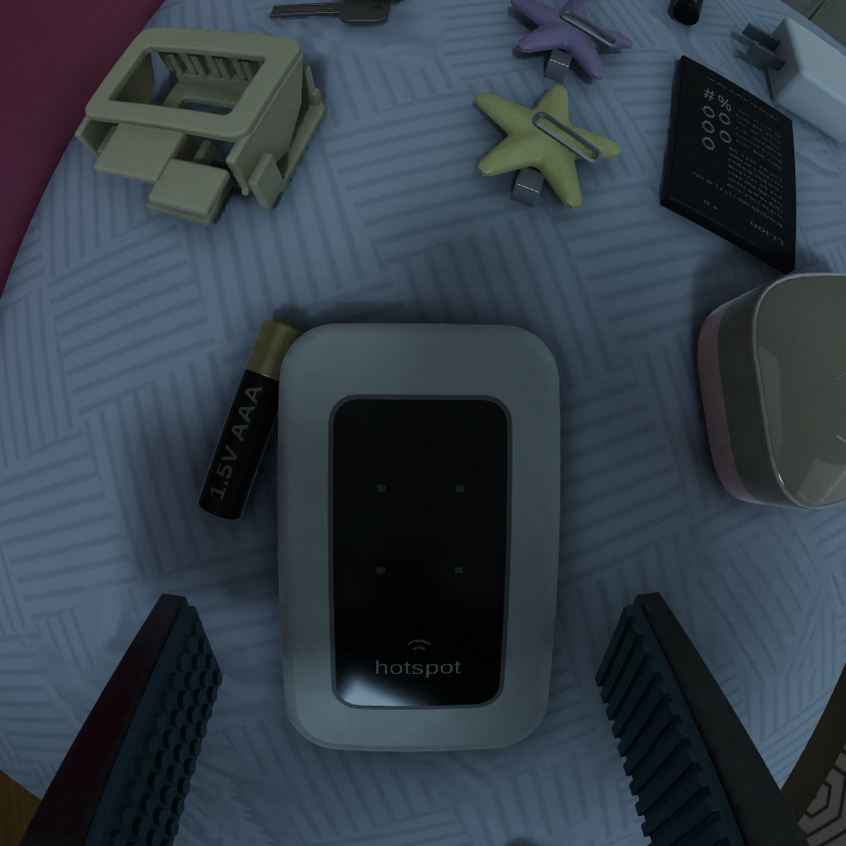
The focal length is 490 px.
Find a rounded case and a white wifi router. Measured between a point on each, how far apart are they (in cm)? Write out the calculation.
Rounded case: pixel (790, 399), depth ≈ 8.2 cm
White wifi router: pixel (425, 464), depth ≈ 9.3 cm
Gap in the image plane ≈ 7.9 cm
Depth gap = 9.3 - 8.2 = 1.1 cm
Total distance = √(gap in the image plane² + depth gap²) = √(7.9² + 1.1²) = 8.0 cm
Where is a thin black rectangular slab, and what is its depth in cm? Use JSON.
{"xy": [723, 150], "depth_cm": 11.1}
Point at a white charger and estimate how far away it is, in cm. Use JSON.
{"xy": [796, 87], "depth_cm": 10.7}
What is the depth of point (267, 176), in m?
0.101
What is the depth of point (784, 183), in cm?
11.1
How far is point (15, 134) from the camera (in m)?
0.094
